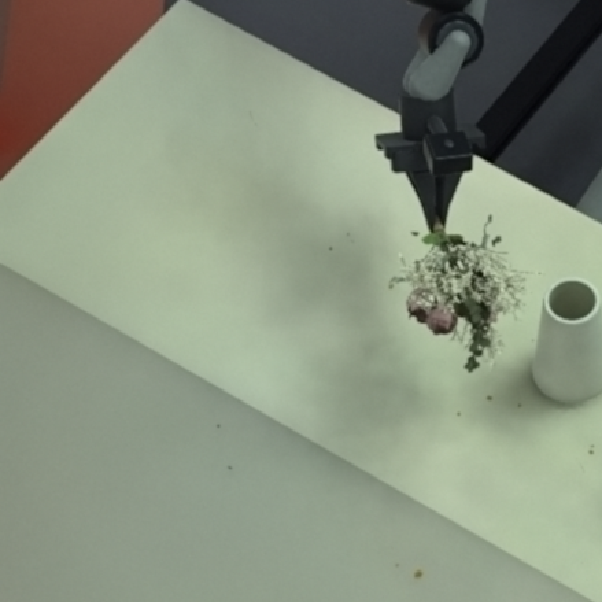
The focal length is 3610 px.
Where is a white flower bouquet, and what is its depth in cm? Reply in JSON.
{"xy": [420, 306], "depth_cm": 356.0}
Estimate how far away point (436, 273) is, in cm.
354.1
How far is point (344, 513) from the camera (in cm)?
360.4
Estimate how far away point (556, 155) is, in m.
4.82
